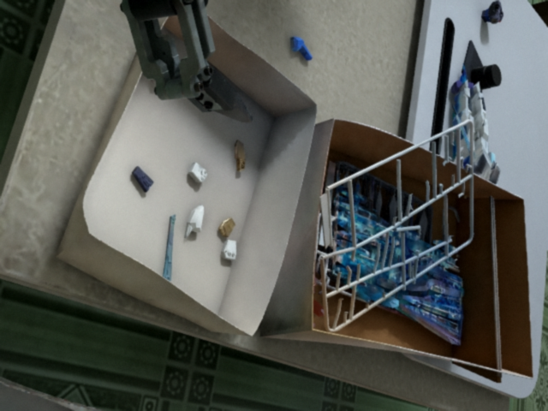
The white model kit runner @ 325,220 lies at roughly 24.5in from the camera.
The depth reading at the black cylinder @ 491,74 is 35.9in.
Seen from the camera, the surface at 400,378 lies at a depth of 31.9in.
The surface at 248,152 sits 25.6in from the camera.
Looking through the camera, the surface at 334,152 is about 28.5in away.
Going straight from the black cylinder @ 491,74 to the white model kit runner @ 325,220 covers 16.4in.
